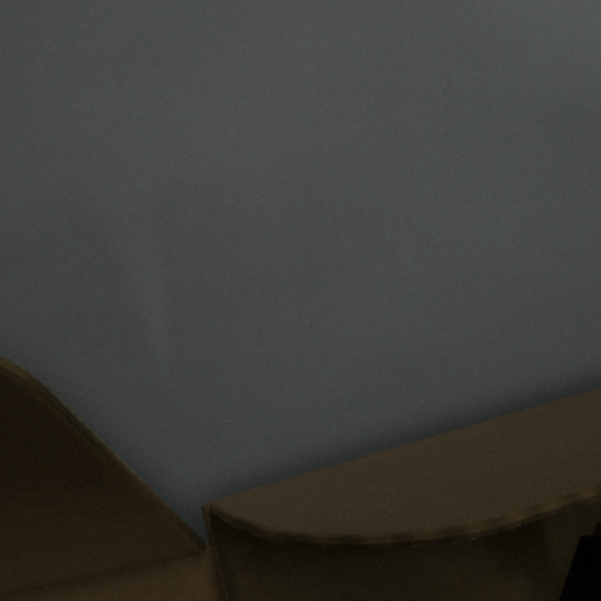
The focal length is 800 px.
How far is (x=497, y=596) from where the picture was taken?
109 millimetres

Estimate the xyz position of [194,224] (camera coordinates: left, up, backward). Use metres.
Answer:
(0.016, 0.012, -0.122)

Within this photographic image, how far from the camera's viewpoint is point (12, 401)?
0.260 ft

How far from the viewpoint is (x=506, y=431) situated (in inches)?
4.03

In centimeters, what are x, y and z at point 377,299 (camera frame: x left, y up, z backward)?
(-1.2, 0.0, -12.2)

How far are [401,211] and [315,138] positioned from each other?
0.057ft

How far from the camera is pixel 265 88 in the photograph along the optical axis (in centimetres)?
12.4

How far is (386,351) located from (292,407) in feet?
0.055

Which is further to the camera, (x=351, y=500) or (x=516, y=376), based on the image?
(x=516, y=376)

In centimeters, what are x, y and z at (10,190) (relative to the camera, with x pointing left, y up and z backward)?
(4.4, 1.7, -12.2)

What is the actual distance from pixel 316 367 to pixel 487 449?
0.034m

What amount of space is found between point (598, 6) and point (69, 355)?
0.097 m

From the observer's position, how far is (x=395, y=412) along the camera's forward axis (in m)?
0.121

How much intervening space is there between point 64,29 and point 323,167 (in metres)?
0.045

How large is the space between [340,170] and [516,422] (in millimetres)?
46

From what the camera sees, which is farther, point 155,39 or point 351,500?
point 155,39

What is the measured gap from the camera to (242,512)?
92 mm

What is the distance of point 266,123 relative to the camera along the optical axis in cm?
12.3

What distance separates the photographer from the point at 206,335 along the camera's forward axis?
0.121 meters

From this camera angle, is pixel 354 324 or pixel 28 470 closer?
pixel 28 470

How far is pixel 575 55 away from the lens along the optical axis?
0.411ft
